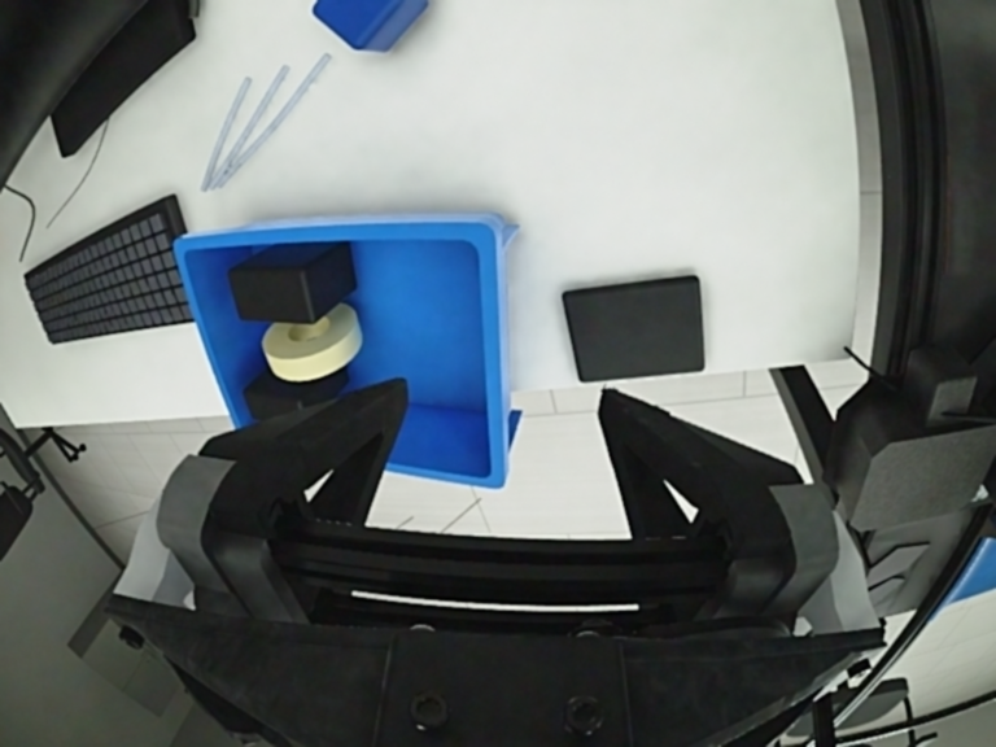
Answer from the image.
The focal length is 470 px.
Would a move to the left bring the gripper in line with the box near column 261, row 282? Return a boolean. True
Which one is closer to the fingertips here, point column 380, row 341 or the black rectangular slab near column 621, row 330? black rectangular slab near column 621, row 330
Need the left-right offset of point column 921, row 458 wrt the fingertips. Use meters. Count right as positive. 0.258
If the hand keeps moving straight where it points, how far until the fingertips are level with the box near column 261, row 282 (meters)? 0.127
Is it a move to the right to line the TCP up with point column 575, row 223? Return a boolean. True
Forward gap along the gripper's axis between gripper tips and point column 575, row 223 (meters)? 0.154
